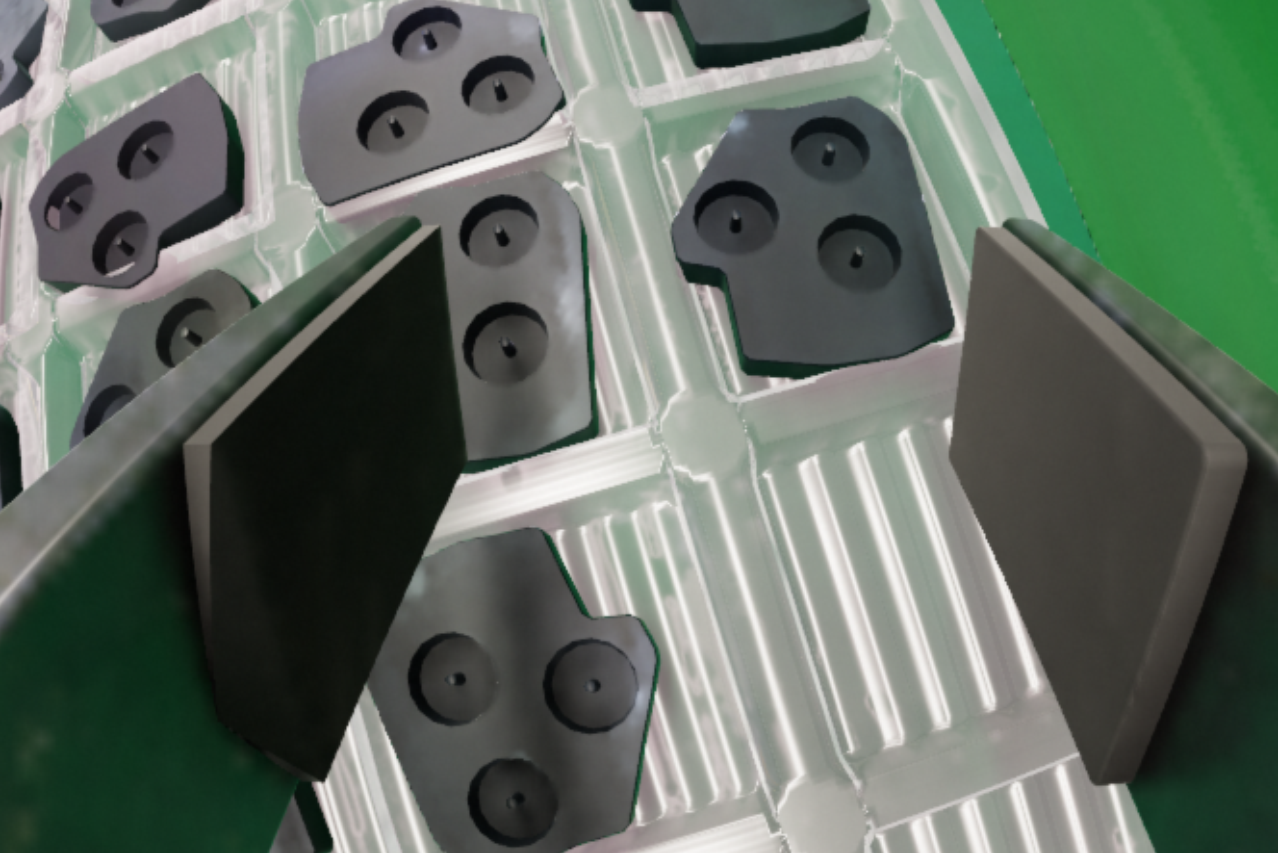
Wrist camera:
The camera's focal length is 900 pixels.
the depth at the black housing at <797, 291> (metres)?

about 0.134 metres

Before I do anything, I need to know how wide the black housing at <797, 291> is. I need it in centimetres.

about 4.0 centimetres

